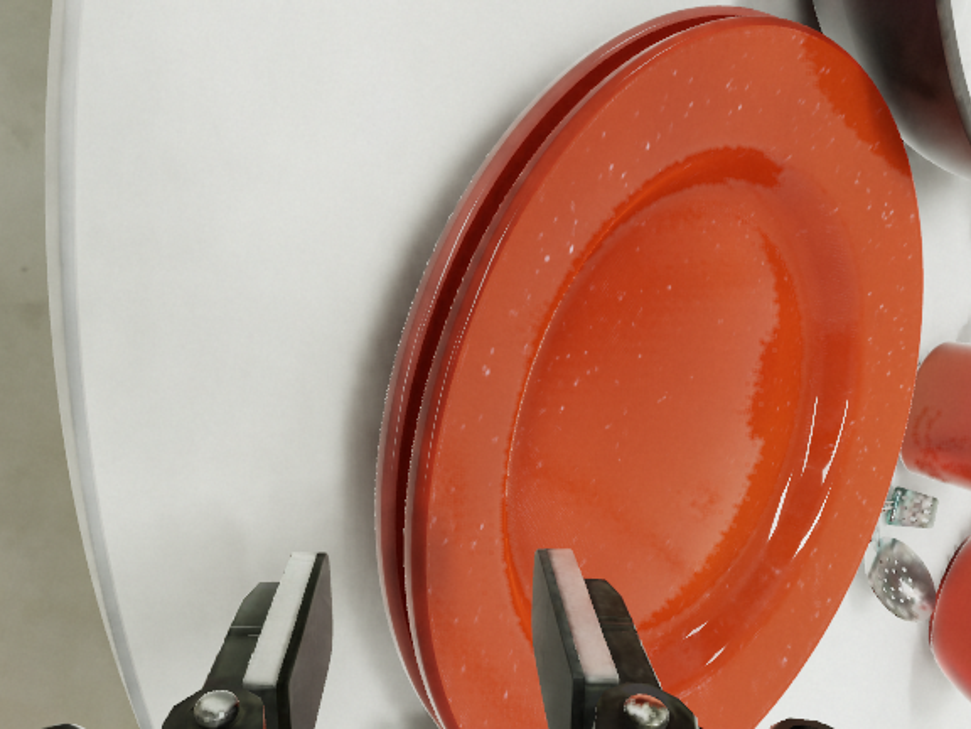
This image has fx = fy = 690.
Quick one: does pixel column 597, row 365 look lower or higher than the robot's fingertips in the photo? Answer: higher
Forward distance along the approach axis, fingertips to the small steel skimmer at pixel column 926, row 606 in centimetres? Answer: 21.6 centimeters
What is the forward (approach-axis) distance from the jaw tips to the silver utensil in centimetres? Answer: 24.6 centimeters
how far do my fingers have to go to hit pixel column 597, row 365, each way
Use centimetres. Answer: 4.9 centimeters to the right, then 2.1 centimeters up, then 8.6 centimeters forward
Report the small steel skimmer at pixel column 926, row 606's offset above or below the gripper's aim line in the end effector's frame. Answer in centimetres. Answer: 15.3 centimeters down
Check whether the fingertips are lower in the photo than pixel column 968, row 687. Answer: no
